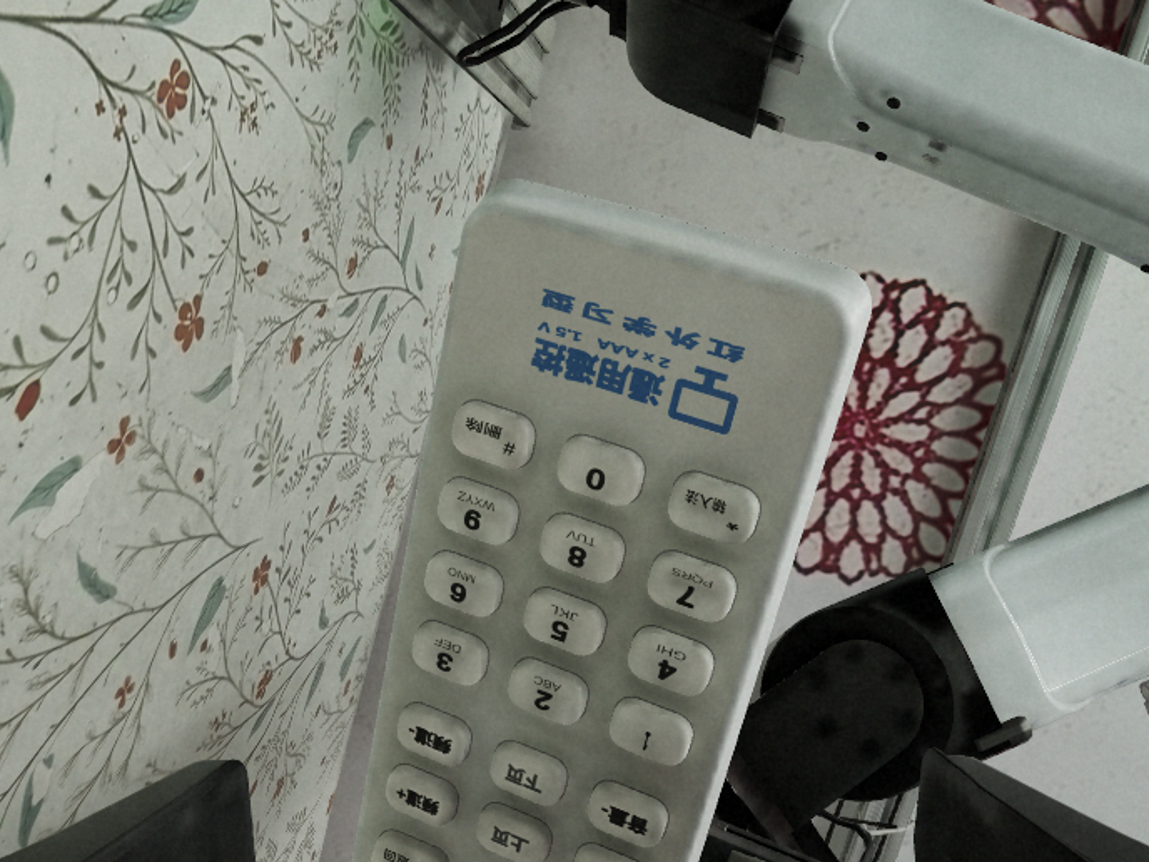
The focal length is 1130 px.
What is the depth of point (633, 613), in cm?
14.2
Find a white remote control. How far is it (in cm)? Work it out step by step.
Location: (638, 570)
Opposite edges: (404, 566), (771, 630)
Apparent size = sqrt((771 - 404)^2 + (630 - 566)^2) = 373 px
Real size: about 4.9 cm
Depth = focal length * real size / apparent size = 1130 * 4.9 / 373 = 14.8 cm
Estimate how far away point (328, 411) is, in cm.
52.6
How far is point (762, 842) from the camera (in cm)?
26.5
